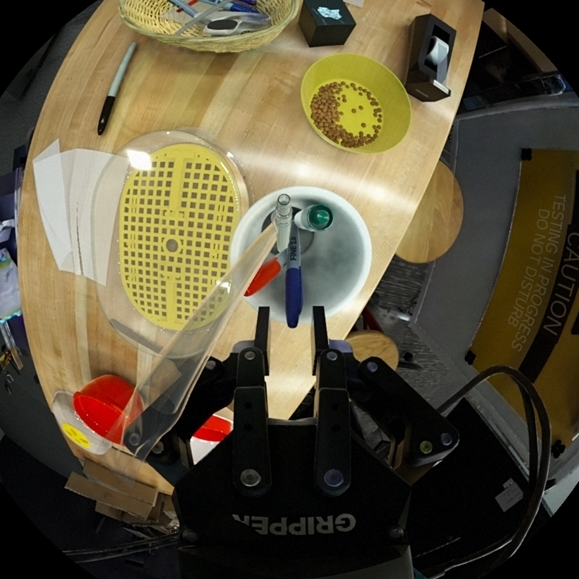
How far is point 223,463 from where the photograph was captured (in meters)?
0.07

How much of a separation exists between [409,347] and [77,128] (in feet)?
6.52

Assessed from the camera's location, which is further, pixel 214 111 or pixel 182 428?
pixel 214 111

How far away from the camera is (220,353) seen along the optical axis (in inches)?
12.87

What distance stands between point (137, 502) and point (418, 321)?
1490 millimetres

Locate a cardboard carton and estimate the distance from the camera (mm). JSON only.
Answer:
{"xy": [138, 500], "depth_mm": 453}

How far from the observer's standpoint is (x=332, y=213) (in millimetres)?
136

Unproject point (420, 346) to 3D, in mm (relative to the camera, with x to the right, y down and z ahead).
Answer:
(1018, 442, 1635)

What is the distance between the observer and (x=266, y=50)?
17.9 centimetres

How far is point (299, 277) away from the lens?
17.2 cm

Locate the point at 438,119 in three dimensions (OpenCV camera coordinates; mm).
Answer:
(203, -231, 223)

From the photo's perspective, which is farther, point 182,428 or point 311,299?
point 311,299

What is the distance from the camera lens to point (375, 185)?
0.26 metres

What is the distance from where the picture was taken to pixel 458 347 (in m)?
0.84

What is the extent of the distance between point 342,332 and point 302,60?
363 mm

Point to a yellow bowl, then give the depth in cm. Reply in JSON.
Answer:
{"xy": [353, 68], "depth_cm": 17.7}

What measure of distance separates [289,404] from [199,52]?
1.765ft

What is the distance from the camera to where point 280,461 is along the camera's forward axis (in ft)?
0.22

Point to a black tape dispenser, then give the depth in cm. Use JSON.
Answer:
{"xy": [432, 82], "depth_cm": 15.2}

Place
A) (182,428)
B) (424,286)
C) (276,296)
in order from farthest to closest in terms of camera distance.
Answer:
(424,286), (276,296), (182,428)
